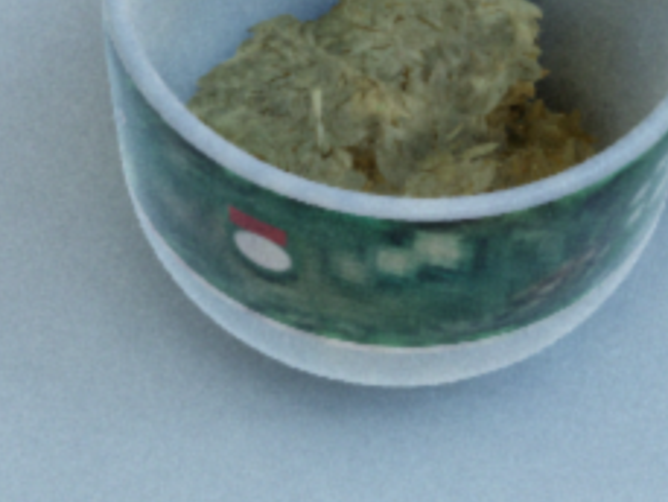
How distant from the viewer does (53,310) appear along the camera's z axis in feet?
1.540

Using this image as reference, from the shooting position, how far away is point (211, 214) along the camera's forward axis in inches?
15.70

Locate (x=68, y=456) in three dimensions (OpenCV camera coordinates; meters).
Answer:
(-0.056, 0.043, 0.449)

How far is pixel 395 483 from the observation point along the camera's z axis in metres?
0.449

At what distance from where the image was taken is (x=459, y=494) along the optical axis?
17.63 inches

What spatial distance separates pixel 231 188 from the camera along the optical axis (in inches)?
15.22

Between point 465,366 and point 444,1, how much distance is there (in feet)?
0.313

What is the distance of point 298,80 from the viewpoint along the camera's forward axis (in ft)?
1.558

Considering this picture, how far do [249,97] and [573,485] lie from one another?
0.111 meters

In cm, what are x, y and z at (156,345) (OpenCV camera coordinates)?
(-3.9, 2.1, 46.5)

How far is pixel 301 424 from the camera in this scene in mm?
456

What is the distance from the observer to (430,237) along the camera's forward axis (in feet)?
1.253

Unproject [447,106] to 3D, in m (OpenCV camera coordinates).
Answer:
(0.025, -0.032, 0.470)

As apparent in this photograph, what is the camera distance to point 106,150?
49.5cm
